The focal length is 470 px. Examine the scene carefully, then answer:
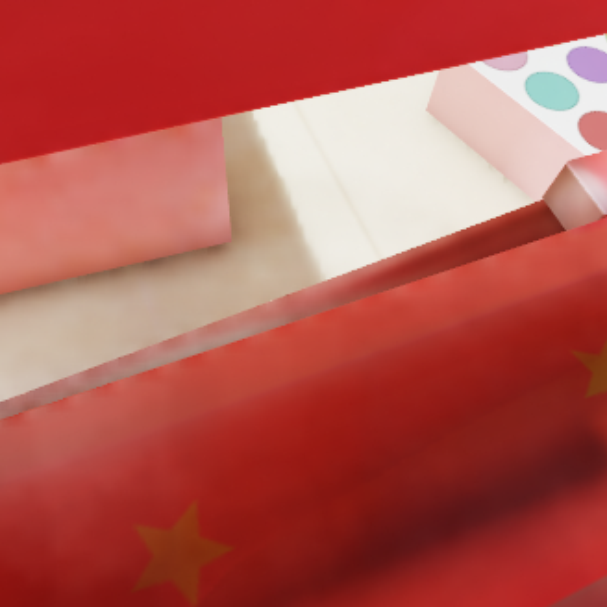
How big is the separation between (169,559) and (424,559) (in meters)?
0.037

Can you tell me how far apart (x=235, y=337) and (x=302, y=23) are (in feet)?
0.232

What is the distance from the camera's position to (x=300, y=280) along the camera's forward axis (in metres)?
0.191

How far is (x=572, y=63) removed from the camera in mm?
227

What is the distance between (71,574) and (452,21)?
76 millimetres

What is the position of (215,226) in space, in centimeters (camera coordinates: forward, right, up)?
(18.7, -3.3, 2.5)

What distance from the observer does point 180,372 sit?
0.077 metres

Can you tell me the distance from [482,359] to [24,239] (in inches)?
5.77

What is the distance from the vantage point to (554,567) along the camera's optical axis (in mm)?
65

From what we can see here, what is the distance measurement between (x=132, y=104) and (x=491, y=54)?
1.33 inches

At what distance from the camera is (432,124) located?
245mm

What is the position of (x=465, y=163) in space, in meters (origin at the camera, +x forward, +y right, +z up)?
(0.233, 0.072, 0.058)

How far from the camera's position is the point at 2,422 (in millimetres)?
70

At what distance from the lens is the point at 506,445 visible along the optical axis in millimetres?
75

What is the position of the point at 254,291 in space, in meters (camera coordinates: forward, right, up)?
(0.186, -0.019, 0.002)

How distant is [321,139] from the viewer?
0.767ft

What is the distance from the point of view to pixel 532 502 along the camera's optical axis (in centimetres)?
7.0
